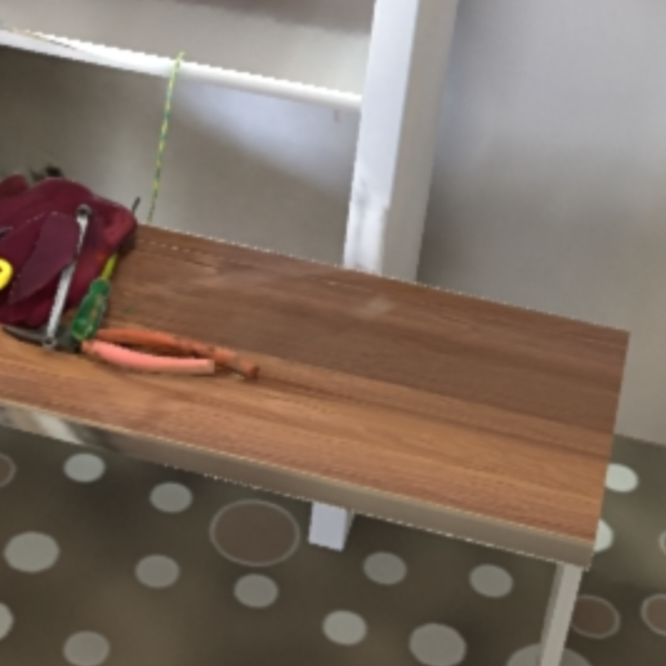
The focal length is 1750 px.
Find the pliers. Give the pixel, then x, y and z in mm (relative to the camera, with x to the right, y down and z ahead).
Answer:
(76, 345), at (-291, 14, 1983)

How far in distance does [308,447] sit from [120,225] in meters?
0.400

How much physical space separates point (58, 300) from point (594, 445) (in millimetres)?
628

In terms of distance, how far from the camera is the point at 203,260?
7.043ft

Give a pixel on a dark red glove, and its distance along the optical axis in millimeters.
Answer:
[28,243], 2057 millimeters

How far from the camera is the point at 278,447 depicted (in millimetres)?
1903

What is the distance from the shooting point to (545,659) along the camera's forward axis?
2107mm

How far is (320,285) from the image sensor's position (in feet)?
6.989

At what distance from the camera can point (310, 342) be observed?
2045mm

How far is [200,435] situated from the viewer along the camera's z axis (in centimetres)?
190.7

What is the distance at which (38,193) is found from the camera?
2.149 m

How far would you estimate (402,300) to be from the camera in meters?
2.123

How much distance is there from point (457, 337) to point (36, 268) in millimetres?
501

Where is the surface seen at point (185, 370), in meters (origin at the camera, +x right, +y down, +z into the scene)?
(-0.166, 0.042, 1.970)

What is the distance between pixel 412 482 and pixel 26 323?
1.598ft

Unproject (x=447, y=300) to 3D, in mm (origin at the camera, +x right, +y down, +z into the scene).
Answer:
(139, -40, 2131)
